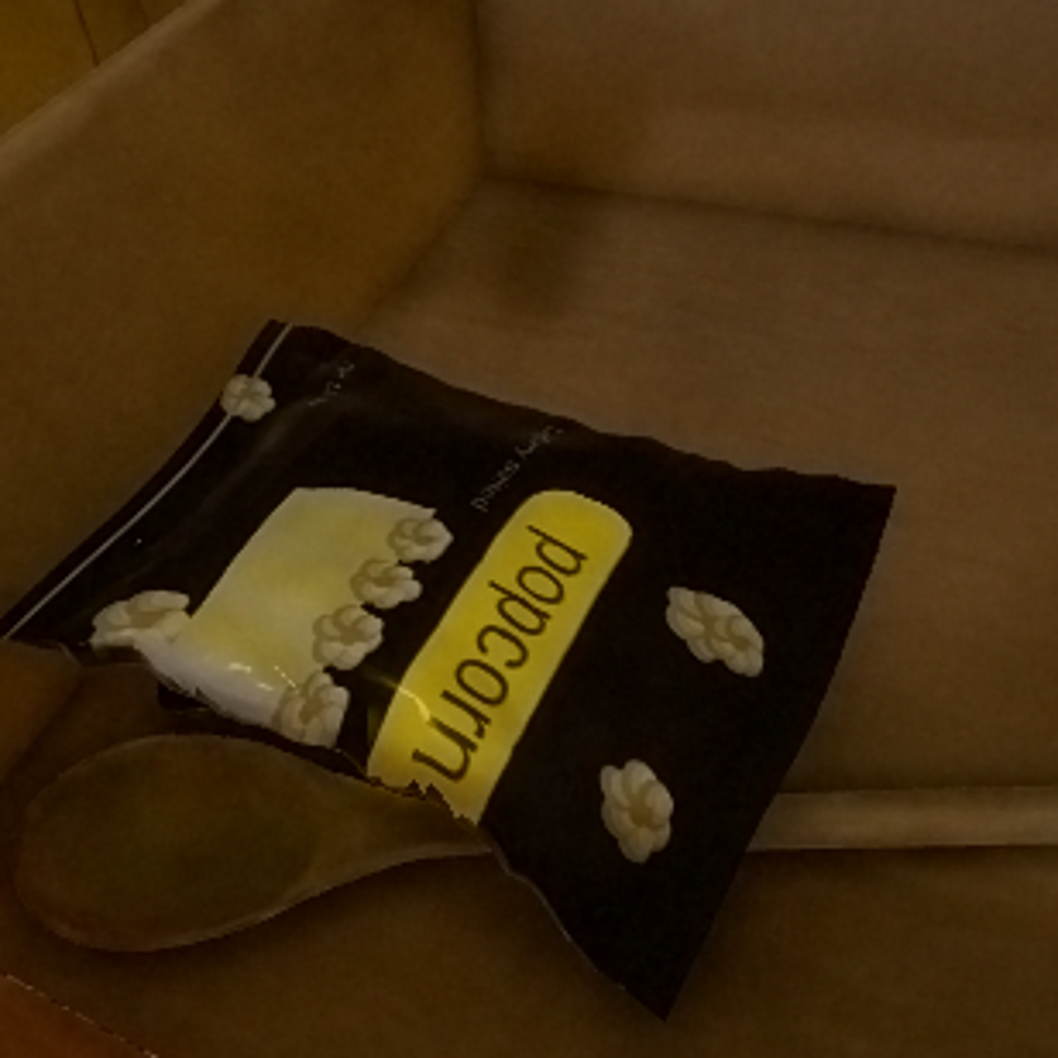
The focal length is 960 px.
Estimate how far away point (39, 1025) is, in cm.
7.6
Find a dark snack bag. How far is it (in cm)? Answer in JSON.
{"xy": [644, 764], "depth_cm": 19.2}
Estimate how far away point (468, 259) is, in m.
0.39
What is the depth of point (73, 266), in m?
0.23
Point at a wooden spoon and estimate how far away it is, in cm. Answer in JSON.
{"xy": [152, 836], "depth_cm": 23.3}
